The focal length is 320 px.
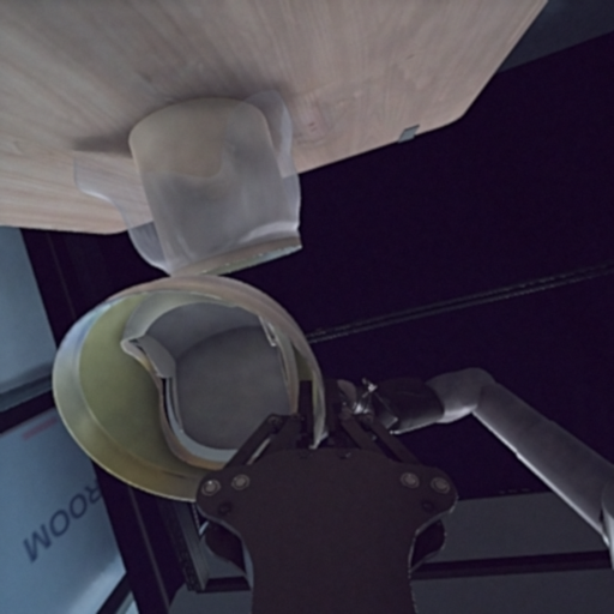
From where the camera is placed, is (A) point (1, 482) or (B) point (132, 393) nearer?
(B) point (132, 393)

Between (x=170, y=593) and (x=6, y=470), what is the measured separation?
905 millimetres

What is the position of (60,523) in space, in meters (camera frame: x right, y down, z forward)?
(-1.035, 0.909, 1.360)

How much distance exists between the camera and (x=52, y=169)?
302mm

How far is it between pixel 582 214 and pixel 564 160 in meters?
0.234

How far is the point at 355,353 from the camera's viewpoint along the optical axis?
1.541 m

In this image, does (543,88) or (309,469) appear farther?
(543,88)

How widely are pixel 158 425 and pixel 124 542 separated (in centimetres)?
154.0

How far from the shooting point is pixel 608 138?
4.118ft

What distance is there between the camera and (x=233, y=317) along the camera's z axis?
9.05 inches

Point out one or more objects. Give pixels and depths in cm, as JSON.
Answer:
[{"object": "tabletop bin", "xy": [234, 157], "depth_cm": 23.9}]

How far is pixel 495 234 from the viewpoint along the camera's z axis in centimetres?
139.2

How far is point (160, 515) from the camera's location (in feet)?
4.960

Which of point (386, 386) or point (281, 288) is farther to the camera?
point (281, 288)

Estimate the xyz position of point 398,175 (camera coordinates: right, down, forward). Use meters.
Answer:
(0.395, -0.566, 1.395)

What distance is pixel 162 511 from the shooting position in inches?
59.22

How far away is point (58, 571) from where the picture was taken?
1.308 metres

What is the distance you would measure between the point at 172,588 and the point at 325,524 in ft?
6.466
